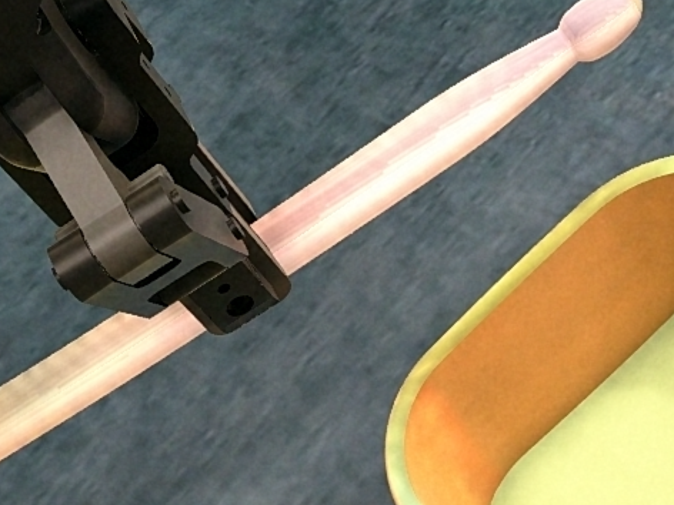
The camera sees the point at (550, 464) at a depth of 19.9 in.
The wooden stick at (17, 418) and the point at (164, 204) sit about 4.9 in from each other.
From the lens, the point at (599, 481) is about 19.6 in away.
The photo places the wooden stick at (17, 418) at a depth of 18.2 in.
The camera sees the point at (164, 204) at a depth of 14.0 in.
